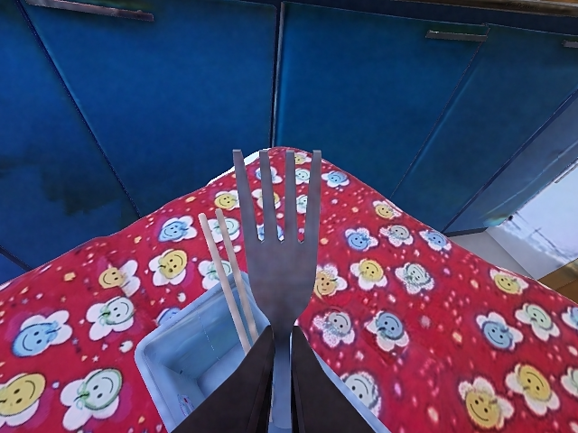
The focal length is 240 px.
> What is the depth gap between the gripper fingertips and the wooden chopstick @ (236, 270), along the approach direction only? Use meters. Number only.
0.038
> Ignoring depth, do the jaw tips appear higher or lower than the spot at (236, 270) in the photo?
Lower.
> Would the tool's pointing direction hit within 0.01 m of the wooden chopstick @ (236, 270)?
Nope.
